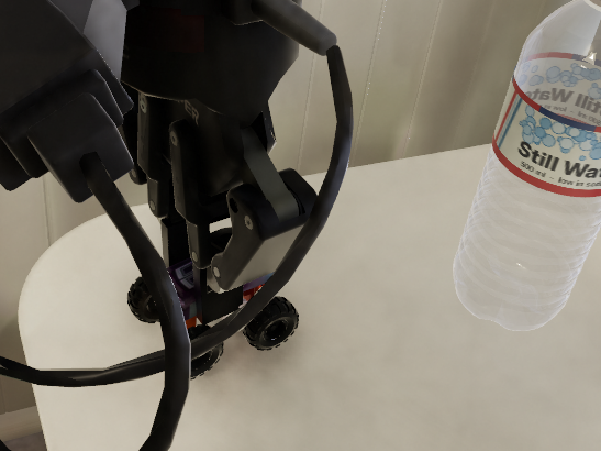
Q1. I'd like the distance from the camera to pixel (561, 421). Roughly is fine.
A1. approximately 41 centimeters

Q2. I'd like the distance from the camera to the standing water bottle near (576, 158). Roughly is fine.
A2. approximately 37 centimeters

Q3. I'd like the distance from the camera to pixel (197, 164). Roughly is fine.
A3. approximately 31 centimeters

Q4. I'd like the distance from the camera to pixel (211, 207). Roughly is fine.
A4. approximately 33 centimeters

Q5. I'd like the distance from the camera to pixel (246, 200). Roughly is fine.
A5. approximately 29 centimeters

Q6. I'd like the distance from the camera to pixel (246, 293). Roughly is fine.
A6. approximately 40 centimeters

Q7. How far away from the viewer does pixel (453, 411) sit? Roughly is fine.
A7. approximately 40 centimeters

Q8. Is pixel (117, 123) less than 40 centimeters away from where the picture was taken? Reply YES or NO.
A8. YES

